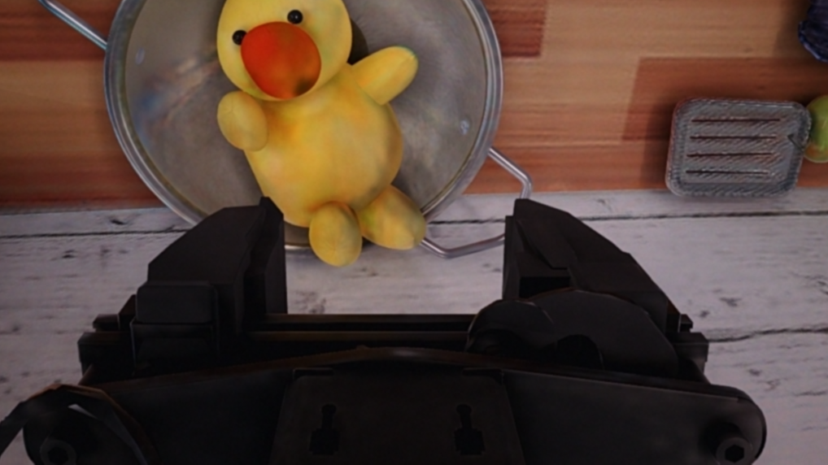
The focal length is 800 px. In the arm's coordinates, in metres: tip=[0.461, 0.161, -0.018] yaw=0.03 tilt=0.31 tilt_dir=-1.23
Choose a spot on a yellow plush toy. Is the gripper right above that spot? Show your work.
Yellow plush toy: pixel (324, 140)
Going straight down, the gripper lands at: (377, 146)
Gap right in the picture: about -0.013 m
Gap up in the picture: about 0.004 m
Picture right, in the arm's axes = (cos(yaw), sin(yaw)) = (cos(0.03), sin(0.03)) = (1.000, 0.030)
Picture up, in the arm's axes = (-sin(yaw), cos(yaw)) = (-0.030, 1.000)
Move = gap right * picture right + gap up * picture up = -0.013 * (1.000, 0.030) + 0.004 * (-0.030, 1.000) = (-0.013, 0.004) m
Goal = tip + move = (0.461, 0.161) + (-0.013, 0.004) = (0.448, 0.165) m
Length of the move = sqrt((-0.013)^2 + 0.004^2) = 0.014 m
Lined up (within 0.02 m)? 0.014 < 0.02, so yes
